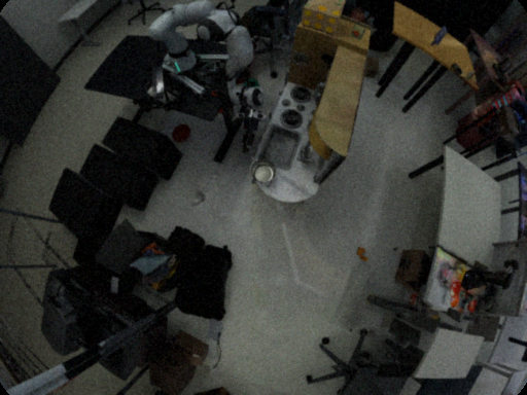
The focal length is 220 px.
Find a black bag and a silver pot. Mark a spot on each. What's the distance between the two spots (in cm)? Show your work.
Black bag: at (182, 240), depth ≈ 128.8 cm
Silver pot: at (264, 174), depth ≈ 118.1 cm
Difference in the image plane ≈ 63.2 cm
Depth difference = 128.8 − 118.1 = 10.7 cm
Total distance = √(difference in the image plane² + depth difference²) = √(63.2² + 10.7²) = 64.1 cm
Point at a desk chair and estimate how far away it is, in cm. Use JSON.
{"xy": [383, 374], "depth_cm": 85.6}
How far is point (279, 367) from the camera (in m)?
1.444
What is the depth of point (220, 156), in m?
1.765
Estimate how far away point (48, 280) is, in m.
0.781
